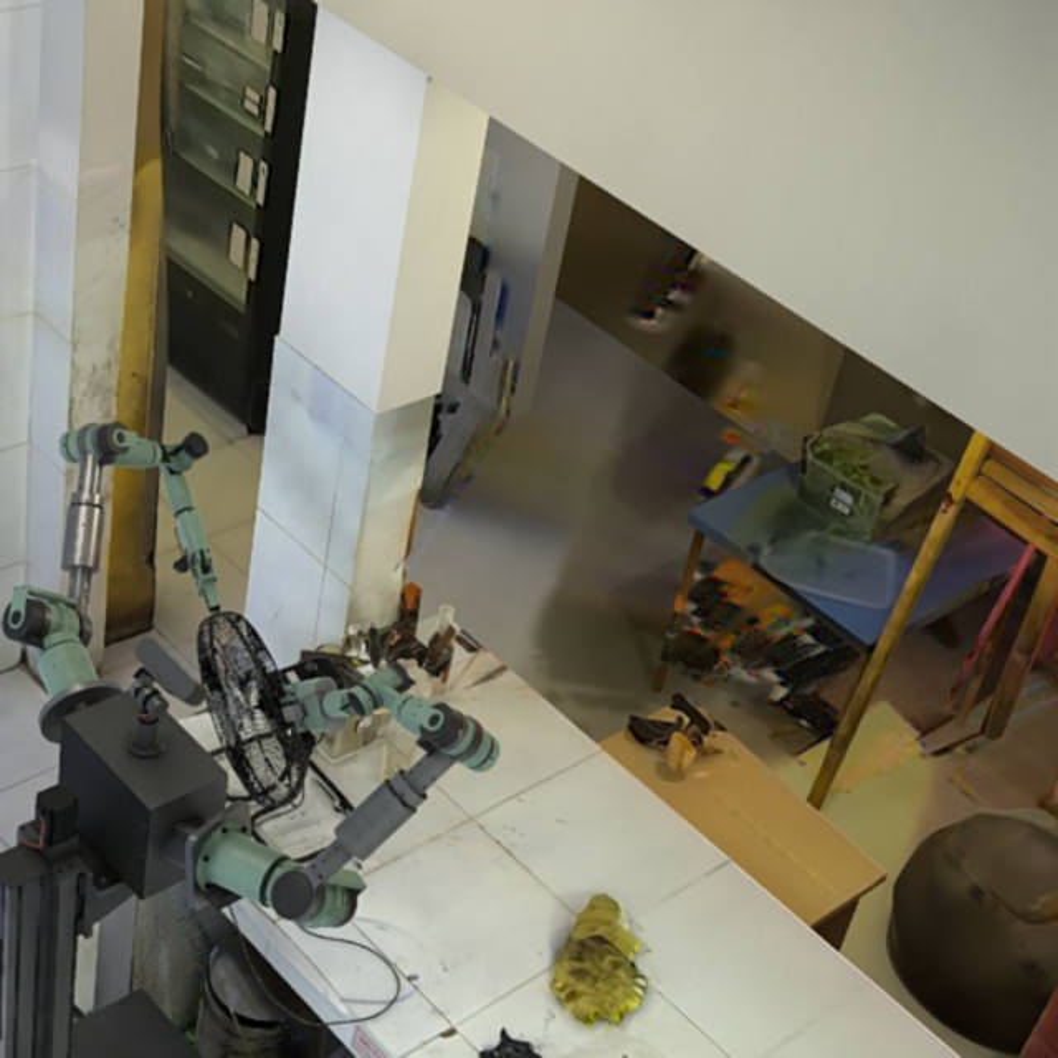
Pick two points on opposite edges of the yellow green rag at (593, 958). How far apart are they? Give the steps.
Physical span: about 18.4 cm
Endpoints: (564, 945), (647, 984)
Span in the image = sqrt((647 - 564)^2 + (984 - 945)^2) = 92 px
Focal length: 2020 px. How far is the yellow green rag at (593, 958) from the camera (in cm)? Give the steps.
Depth = focal length * physical span / span in the image = 2020 * 18.4 / 92 = 404.0 cm
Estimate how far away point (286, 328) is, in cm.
425.4
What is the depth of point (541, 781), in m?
4.428
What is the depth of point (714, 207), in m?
3.250
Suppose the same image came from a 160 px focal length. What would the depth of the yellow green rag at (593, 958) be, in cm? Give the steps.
Depth = focal length * physical span / span in the image = 160 * 18.4 / 92 = 32.0 cm
